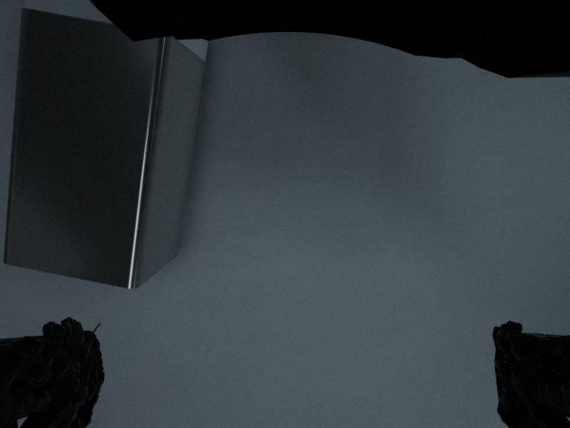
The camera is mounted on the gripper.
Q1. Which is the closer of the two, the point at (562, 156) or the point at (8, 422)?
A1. the point at (8, 422)

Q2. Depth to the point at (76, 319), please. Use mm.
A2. roughly 245 mm

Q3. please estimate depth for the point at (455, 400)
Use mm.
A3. roughly 239 mm

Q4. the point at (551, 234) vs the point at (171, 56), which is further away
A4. the point at (551, 234)

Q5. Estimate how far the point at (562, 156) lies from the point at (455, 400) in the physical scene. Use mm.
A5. roughly 142 mm

